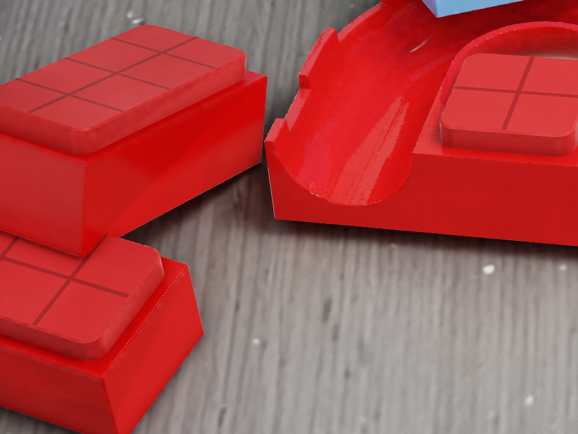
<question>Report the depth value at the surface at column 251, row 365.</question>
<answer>52.2cm.</answer>
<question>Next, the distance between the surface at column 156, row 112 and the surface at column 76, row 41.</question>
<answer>8.0cm.</answer>
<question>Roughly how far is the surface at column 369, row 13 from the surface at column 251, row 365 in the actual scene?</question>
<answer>9.1cm.</answer>
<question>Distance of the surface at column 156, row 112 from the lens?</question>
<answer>52.7cm.</answer>
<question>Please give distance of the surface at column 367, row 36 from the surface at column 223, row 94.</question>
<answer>4.2cm.</answer>
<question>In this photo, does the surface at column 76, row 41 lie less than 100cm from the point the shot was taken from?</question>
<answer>Yep.</answer>
